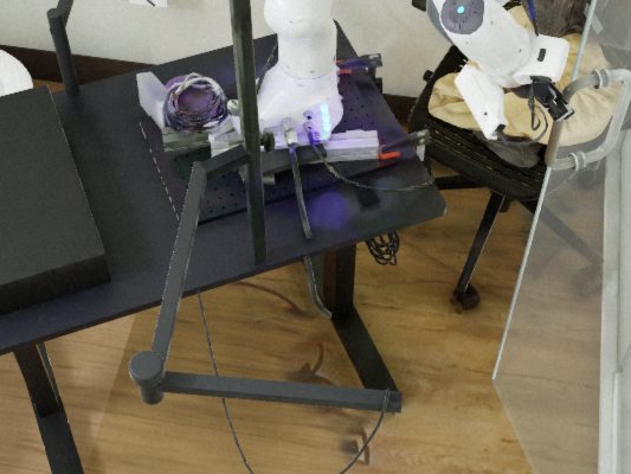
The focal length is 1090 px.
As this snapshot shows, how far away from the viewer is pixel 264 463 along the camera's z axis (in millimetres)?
2616

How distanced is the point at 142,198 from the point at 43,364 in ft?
1.754

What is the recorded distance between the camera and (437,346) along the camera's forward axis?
2813 millimetres

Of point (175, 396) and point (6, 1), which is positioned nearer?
point (175, 396)

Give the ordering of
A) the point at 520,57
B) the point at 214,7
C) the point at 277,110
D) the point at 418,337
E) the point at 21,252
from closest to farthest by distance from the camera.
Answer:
the point at 520,57 → the point at 21,252 → the point at 277,110 → the point at 418,337 → the point at 214,7

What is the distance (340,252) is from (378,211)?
447 mm

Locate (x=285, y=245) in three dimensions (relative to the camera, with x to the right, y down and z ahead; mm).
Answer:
(-56, 17, 2074)

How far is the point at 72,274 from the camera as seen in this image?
1.960 m

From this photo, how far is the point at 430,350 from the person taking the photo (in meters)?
2.807

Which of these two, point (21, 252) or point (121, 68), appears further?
point (121, 68)

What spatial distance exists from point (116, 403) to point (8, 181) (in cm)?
84.3

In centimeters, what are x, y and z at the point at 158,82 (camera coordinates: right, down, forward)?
(-31.9, -31.3, 221.4)

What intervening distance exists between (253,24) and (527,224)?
0.946 m

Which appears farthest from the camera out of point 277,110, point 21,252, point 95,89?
point 95,89

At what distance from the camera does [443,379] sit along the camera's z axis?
2755 mm

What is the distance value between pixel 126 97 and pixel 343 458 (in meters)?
0.999

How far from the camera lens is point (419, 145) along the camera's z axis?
2.203 metres

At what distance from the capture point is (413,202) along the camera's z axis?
2.140 meters

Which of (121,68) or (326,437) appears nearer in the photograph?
(326,437)

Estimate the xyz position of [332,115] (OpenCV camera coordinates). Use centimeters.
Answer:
(3.2, -23.7, 213.9)

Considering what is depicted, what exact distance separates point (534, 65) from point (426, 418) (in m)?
1.267

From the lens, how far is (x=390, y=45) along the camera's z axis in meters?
3.033

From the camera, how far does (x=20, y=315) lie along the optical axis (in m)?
1.977
